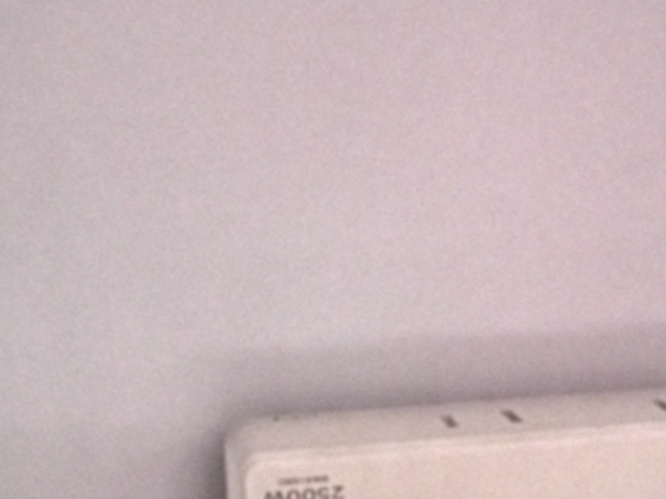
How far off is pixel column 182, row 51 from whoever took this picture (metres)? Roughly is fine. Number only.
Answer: 0.23
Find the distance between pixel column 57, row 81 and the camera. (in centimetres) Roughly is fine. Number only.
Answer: 23
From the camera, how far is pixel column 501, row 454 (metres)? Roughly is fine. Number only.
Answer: 0.22
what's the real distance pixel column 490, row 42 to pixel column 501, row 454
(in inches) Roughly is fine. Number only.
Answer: 3
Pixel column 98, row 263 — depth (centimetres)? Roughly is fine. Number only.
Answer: 23
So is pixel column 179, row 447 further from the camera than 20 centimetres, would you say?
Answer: yes
